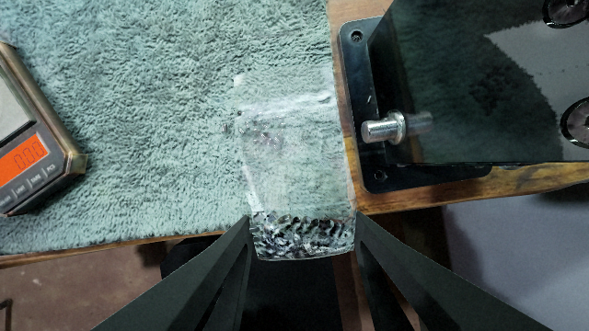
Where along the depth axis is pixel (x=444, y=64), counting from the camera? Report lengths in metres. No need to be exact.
Depth: 0.09 metres.

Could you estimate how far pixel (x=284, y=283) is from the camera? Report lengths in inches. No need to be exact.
It's roughly 27 inches from the lens.

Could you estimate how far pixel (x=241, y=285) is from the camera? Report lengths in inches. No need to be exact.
It's roughly 3 inches from the lens.

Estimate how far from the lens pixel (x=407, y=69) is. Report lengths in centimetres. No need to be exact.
Its depth is about 12 centimetres.

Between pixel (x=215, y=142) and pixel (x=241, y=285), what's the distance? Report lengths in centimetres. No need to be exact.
My estimate is 13 centimetres.

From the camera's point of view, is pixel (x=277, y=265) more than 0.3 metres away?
Yes.

